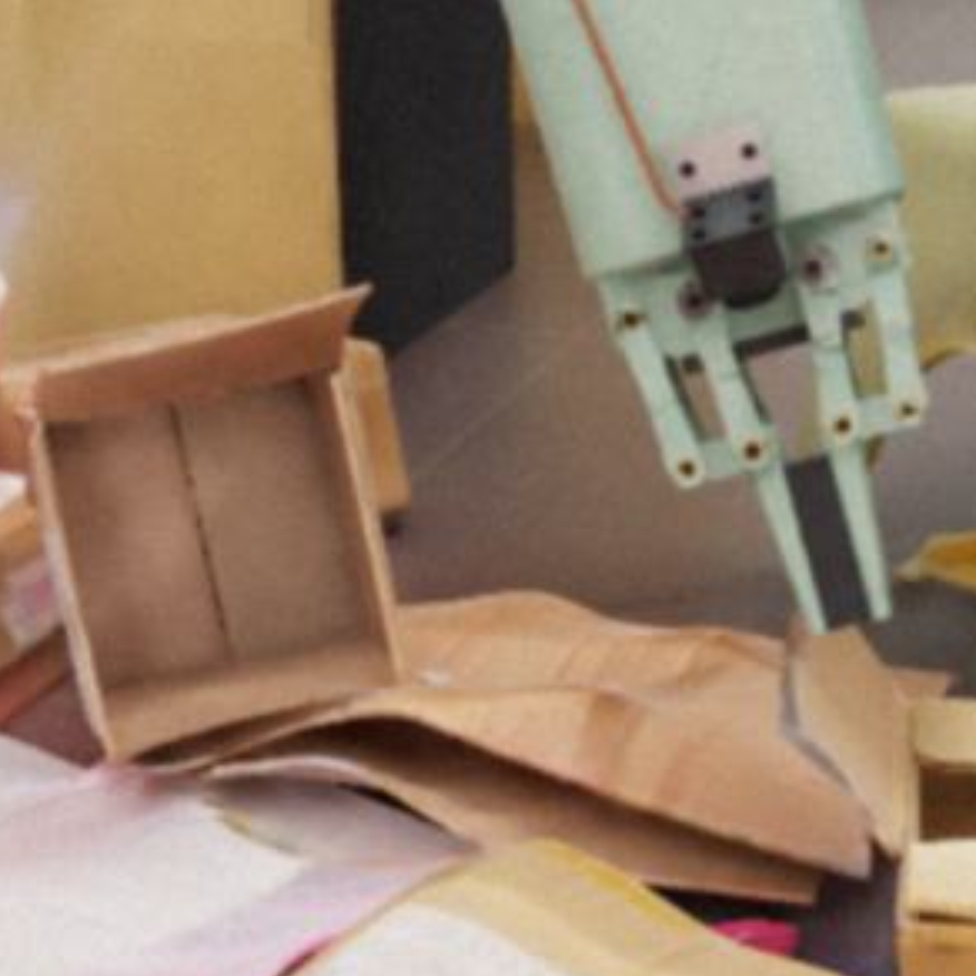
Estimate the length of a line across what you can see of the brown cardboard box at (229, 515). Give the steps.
Actual size ≈ 14.9 cm
Edge pixels: (184, 338), (278, 708)
Size in the image = sqrt((278 - 184)^2 + (708 - 338)^2) = 382 px
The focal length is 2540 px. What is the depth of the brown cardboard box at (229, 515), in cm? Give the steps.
Distance = focal length * actual size / size in the image = 2540 * 14.9 / 382 = 99.1 cm
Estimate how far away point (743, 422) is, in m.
0.724
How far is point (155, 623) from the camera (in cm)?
108.0
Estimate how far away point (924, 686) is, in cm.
111.7
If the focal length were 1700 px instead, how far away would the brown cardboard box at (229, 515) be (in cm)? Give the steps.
Distance = focal length * actual size / size in the image = 1700 * 14.9 / 382 = 66.3 cm
